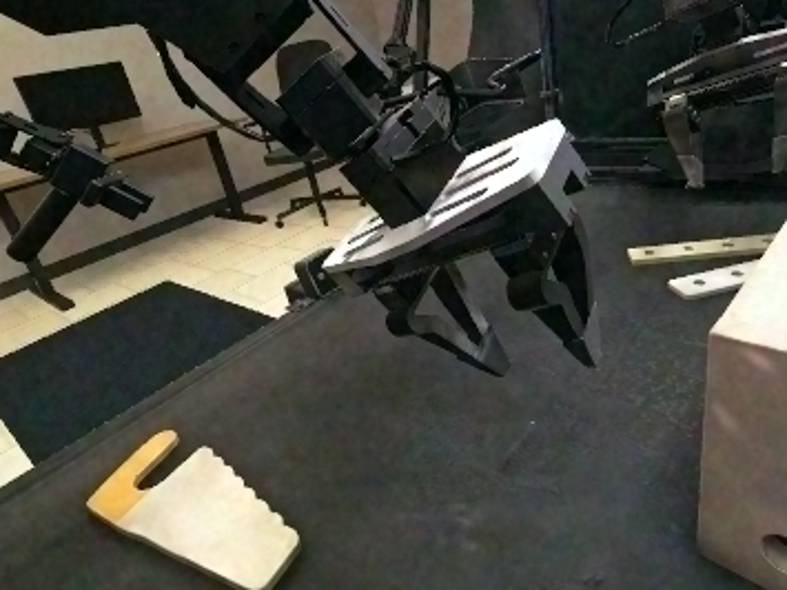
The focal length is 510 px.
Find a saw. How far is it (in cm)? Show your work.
Pixel: (205, 493)
Opposite edges: (177, 558), (223, 466)
Size in pixels = √((223 − 177)² + (558 − 466)²) = 103 px
Physical size ≈ 6.5 cm
Distance from the camera = focal length × physical size / size in pixels = 510 × 6.5 / 103 = 32.2 cm
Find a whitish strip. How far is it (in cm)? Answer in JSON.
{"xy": [708, 287], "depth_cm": 43.8}
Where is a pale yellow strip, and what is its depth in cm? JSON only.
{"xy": [694, 249], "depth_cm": 50.4}
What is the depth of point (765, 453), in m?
0.196
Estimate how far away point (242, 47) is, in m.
0.197
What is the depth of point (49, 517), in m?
0.342
